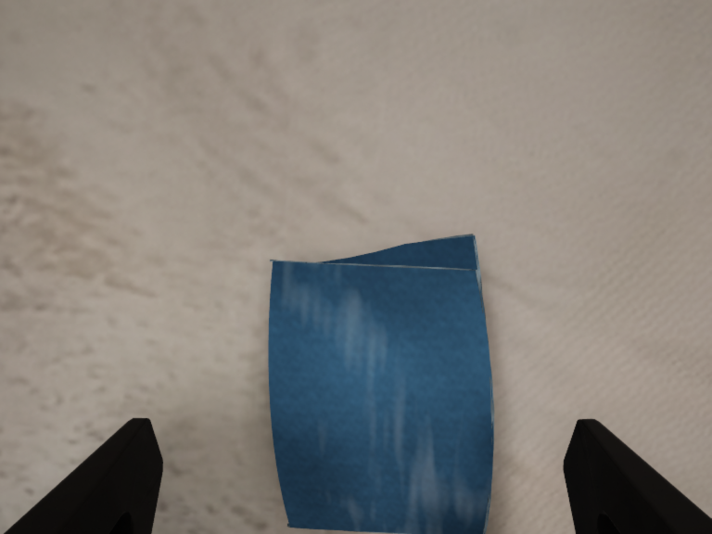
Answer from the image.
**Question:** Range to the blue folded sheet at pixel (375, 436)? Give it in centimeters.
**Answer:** 13.7 centimeters

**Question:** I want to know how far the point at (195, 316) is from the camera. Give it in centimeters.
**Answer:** 14.3 centimeters

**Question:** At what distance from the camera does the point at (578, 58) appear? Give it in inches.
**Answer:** 5.3 inches

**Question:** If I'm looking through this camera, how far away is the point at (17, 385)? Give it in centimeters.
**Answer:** 14.5 centimeters

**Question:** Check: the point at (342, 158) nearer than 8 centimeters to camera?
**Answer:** no

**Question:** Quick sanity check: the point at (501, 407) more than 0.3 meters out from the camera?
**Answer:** no

